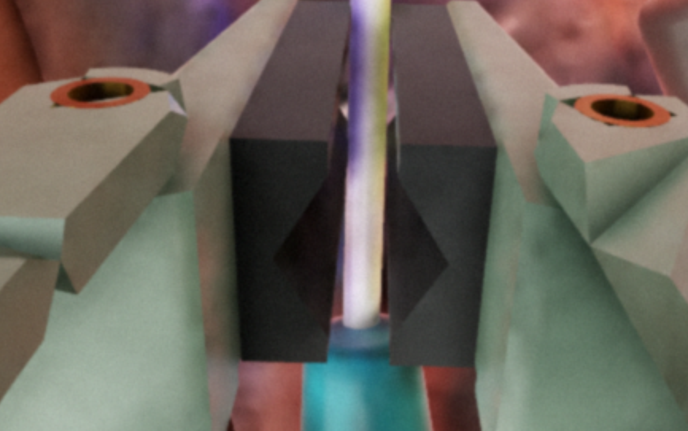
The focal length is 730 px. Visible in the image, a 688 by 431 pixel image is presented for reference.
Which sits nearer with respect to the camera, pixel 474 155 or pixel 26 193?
pixel 26 193

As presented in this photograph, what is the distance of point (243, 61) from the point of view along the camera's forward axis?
0.229 feet

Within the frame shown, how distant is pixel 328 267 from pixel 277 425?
0.092m

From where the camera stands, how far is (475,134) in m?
0.057

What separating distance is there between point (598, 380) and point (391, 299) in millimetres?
23

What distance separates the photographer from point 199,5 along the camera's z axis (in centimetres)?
13.3

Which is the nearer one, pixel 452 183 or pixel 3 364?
pixel 3 364

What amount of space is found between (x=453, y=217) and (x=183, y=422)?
0.025m

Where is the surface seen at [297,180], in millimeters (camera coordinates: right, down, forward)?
(-4, -3, 57)

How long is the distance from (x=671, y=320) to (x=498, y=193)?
1.03 inches

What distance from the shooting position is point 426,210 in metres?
0.058

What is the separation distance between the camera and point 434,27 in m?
0.087

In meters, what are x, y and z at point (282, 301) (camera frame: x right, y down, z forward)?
(-0.005, 0.007, 0.062)

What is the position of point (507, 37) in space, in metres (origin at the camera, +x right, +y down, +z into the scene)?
(0.019, -0.020, 0.080)

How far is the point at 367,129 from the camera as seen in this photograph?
99mm

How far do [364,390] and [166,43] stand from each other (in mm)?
73

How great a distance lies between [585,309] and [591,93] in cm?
1.5

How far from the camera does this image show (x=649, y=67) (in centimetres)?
12.3

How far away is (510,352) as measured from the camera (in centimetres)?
5.0

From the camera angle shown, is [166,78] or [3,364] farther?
[166,78]

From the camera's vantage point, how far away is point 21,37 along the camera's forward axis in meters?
0.153
